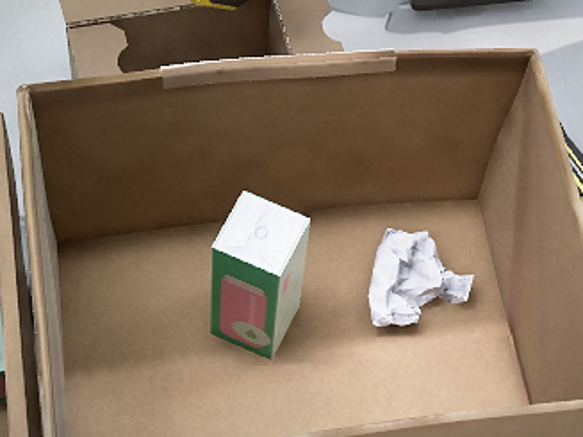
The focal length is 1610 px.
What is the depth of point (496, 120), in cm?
157.7
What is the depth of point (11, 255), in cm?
131.8
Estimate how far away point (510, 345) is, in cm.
163.3
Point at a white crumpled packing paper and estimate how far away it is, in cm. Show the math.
Location: (396, 279)
Opposite edges: (372, 276), (470, 285)
Apparent span = √((470 - 372)² + (285 - 276)²) = 98 px
Actual span ≈ 10.0 cm
Distance from the camera = focal length × actual span / apparent span = 1610 × 10.0 / 98 = 164.3 cm
